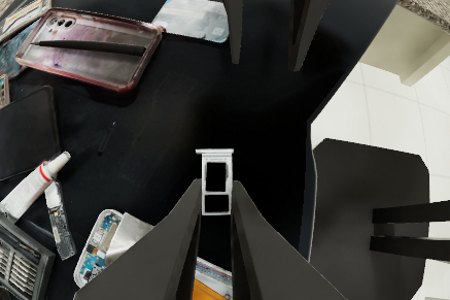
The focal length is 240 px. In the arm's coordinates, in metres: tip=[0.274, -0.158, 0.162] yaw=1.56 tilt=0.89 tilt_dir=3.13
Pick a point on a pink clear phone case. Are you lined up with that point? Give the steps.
Pink clear phone case: at (92, 71)
Spot straight below the gripper: (216, 199)
Offset right in the picture ~ -0.126 m
Offset up in the picture ~ 0.113 m
Picture right, in the arm's axes = (cos(yaw), sin(yaw)) = (cos(1.56), sin(1.56)) = (0.011, 1.000)
Picture up, in the arm's axes = (-sin(yaw), cos(yaw)) = (-1.000, 0.011)
Move = offset right * picture right + offset up * picture up = -0.126 * (0.011, 1.000) + 0.113 * (-1.000, 0.011) = (-0.114, -0.125) m
Goal = tip + move = (0.274, -0.158) + (-0.114, -0.125) = (0.160, -0.283) m
Distance to move = sqrt((-0.114)**2 + (-0.125)**2) = 0.169 m
Lined up (within 0.02 m)? 0.169 >= 0.02, so no
